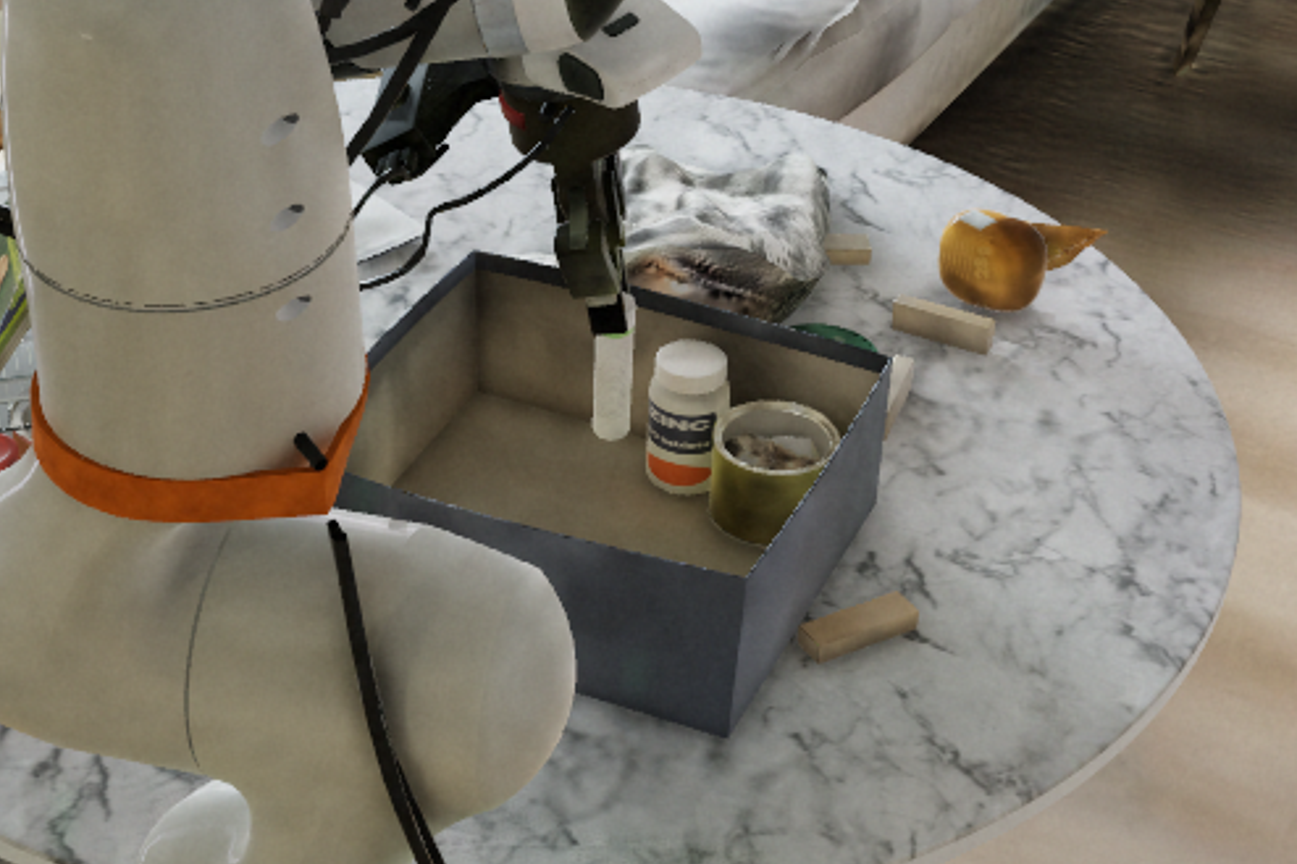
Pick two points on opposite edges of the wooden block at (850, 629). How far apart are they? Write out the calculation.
Real span ≈ 7.9 cm
Endpoints: (801, 647), (914, 606)
Apparent span = √((914 - 801)² + (647 - 606)²) = 120 px
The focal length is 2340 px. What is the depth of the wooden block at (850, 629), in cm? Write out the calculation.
Depth = focal length × real span / apparent span = 2340 × 7.9 / 120 = 154.1 cm
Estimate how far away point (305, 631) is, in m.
0.84
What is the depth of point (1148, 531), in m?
1.58
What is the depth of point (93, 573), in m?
0.82
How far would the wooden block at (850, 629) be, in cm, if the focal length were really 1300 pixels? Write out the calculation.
Depth = focal length × real span / apparent span = 1300 × 7.9 / 120 = 85.6 cm
